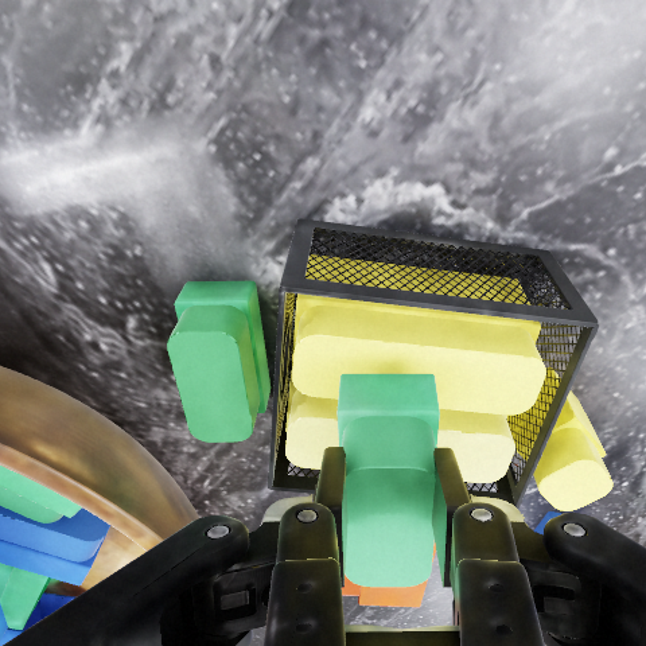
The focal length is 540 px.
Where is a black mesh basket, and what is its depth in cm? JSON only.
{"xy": [573, 303], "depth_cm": 19.5}
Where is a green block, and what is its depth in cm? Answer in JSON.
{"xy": [392, 421], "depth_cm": 16.2}
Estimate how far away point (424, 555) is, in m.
0.17
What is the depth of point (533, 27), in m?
0.19
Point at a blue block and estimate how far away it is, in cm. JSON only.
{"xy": [72, 551], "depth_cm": 28.8}
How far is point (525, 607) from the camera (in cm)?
8.4
